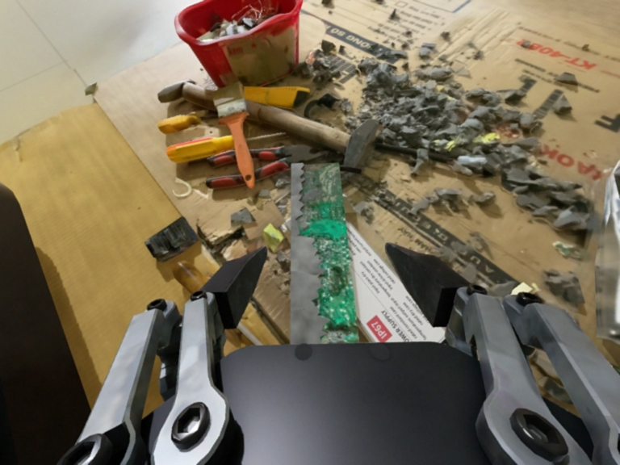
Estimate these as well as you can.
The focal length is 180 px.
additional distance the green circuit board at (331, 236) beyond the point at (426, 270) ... 12 cm
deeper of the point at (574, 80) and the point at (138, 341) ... The point at (574, 80)
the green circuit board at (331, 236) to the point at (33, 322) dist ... 28 cm
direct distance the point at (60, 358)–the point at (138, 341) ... 22 cm
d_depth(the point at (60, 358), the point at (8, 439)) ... 4 cm
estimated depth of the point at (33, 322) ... 16 cm
